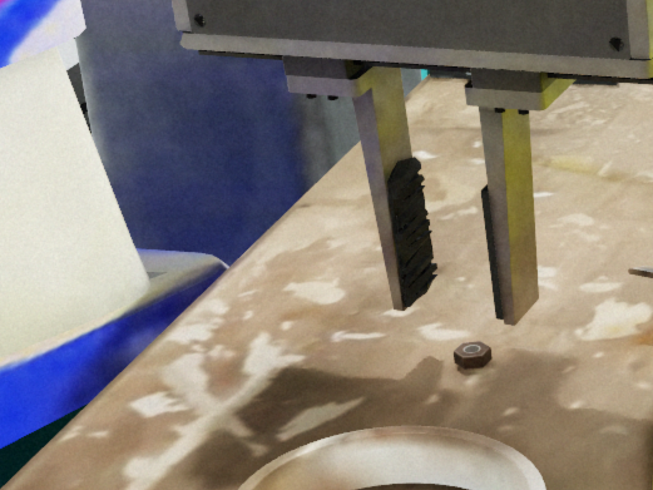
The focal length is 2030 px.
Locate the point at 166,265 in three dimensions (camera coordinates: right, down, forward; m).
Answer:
(-0.067, 0.008, 0.844)

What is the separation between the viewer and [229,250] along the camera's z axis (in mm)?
1140

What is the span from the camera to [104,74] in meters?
1.129

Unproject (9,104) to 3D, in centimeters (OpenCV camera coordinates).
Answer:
(-11.7, -5.2, 75.3)

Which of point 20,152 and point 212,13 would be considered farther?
point 20,152

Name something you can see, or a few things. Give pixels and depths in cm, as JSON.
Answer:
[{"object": "small dark brown nut", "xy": [483, 354], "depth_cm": 68.8}]

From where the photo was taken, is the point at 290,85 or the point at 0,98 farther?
the point at 0,98

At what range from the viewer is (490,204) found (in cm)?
64.9

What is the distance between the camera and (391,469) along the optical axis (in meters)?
0.624

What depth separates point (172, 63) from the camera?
1.105m

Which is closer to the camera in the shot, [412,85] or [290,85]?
[290,85]

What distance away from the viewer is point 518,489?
59.6cm

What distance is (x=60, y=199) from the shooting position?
77.8cm

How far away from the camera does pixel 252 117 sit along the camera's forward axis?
109.6 centimetres

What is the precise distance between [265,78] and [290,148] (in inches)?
1.60

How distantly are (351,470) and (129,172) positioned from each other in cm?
55.1

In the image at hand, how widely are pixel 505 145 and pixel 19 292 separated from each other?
8.95 inches

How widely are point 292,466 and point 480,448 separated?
0.057m
